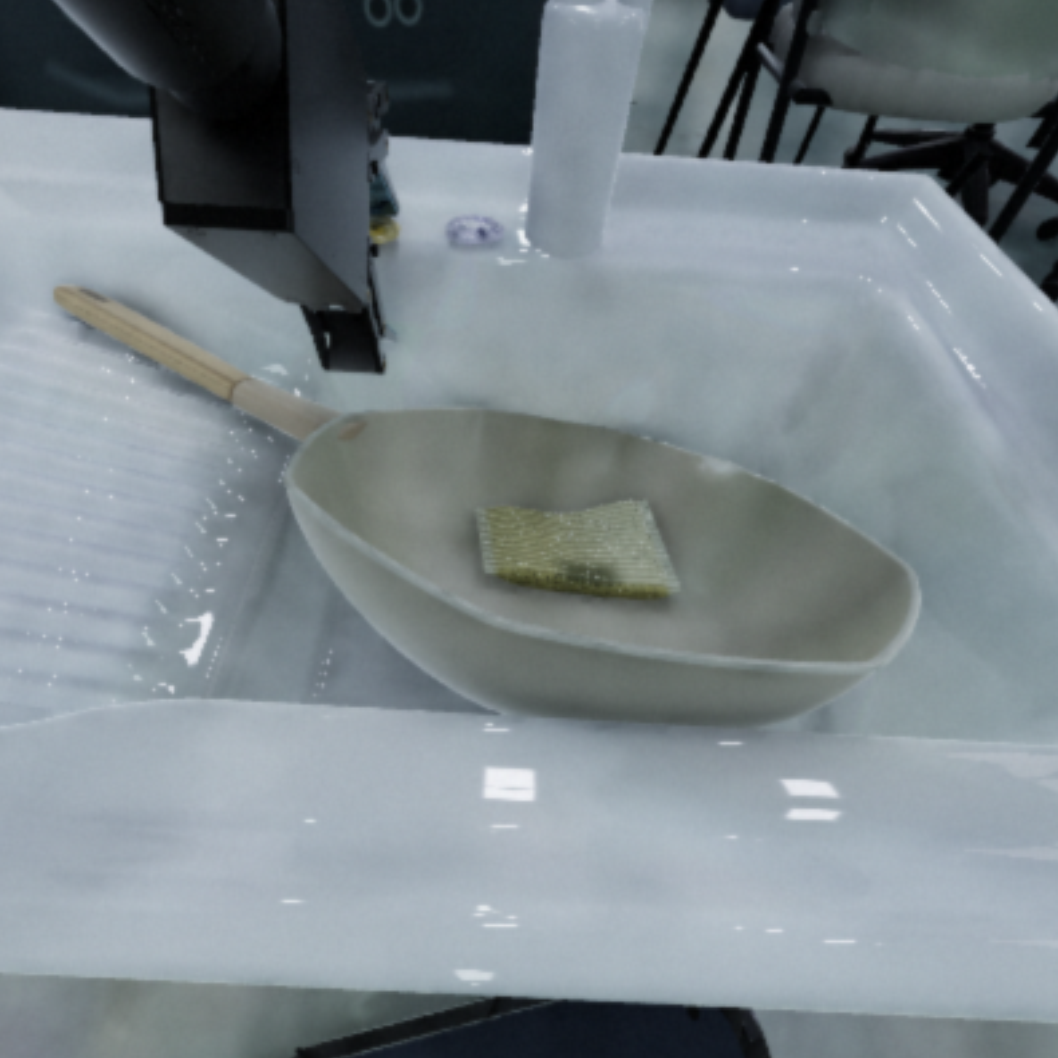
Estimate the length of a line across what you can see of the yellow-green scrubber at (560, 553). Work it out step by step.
Physical size ≈ 13.0 cm
Edges: (482, 557), (663, 548)
Size in pixels = √((663 - 482)² + (557 - 548)²) = 181 px
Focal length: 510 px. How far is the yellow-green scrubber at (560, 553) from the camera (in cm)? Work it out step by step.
Distance from the camera = focal length × physical size / size in pixels = 510 × 13.0 / 181 = 36.6 cm
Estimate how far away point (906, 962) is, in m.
0.12
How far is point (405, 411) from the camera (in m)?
0.35
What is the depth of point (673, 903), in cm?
12.4
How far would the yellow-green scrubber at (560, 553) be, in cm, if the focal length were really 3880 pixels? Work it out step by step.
Distance from the camera = focal length × physical size / size in pixels = 3880 × 13.0 / 181 = 278.7 cm
